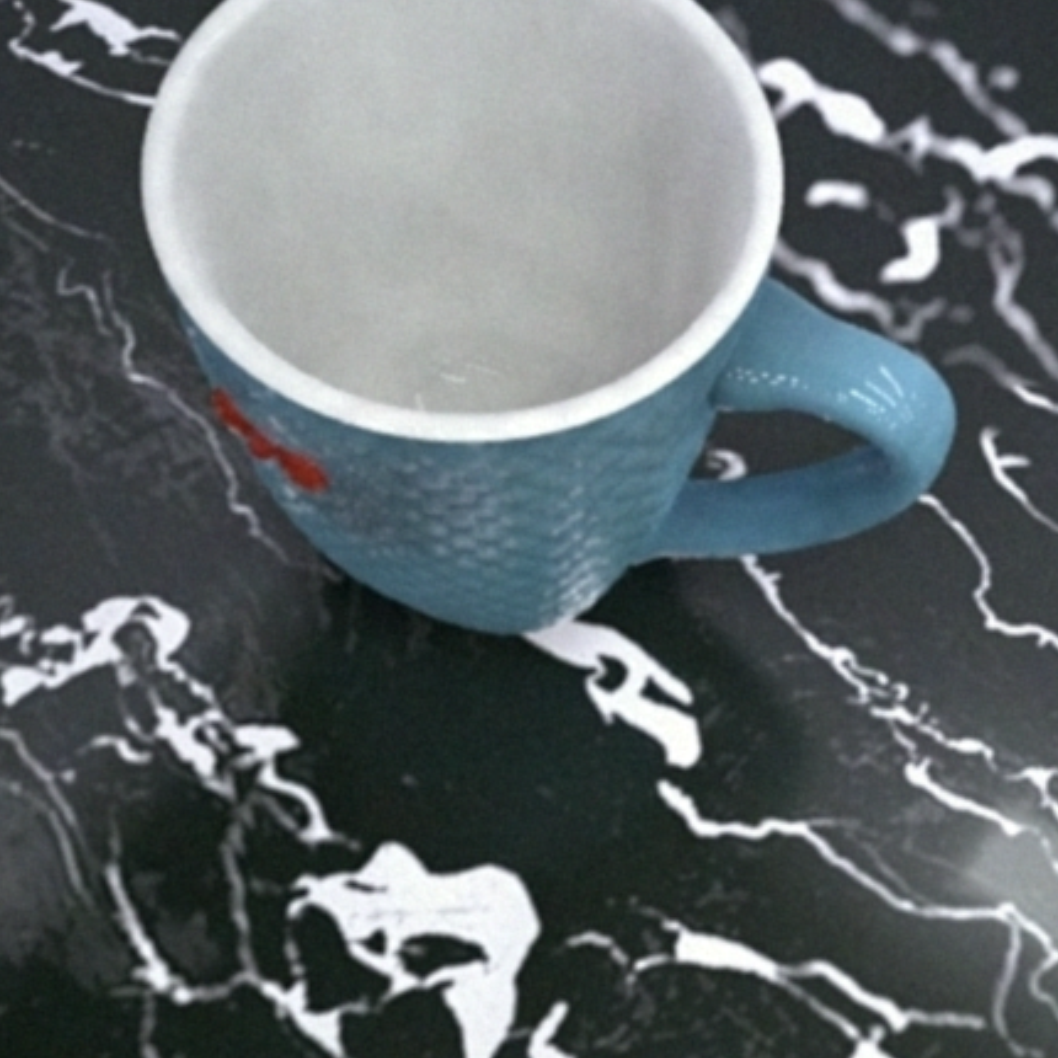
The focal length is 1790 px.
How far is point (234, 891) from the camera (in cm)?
29.9
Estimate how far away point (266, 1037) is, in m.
0.291
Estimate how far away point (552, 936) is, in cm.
30.2
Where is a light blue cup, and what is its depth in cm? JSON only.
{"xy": [429, 234], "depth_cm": 30.8}
